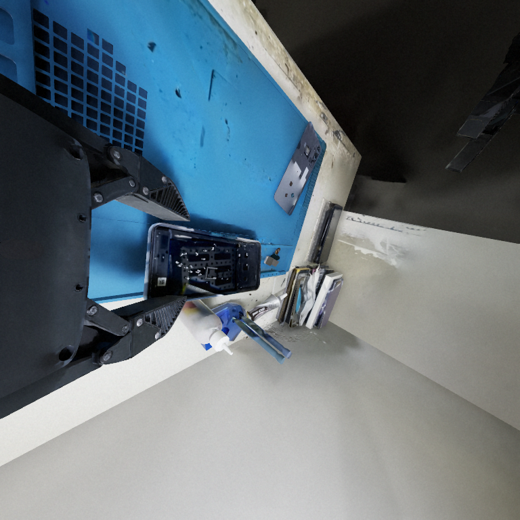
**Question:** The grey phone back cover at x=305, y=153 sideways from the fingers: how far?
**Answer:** right: 15.8 cm

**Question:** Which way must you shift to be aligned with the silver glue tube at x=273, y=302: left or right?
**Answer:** right

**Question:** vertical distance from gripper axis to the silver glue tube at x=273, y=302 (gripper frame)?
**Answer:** down: 8.9 cm

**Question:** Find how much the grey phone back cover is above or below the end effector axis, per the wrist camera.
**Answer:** up: 20.3 cm

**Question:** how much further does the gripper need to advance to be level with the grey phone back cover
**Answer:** 15.3 cm

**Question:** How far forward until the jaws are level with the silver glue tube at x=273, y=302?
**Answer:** 22.2 cm

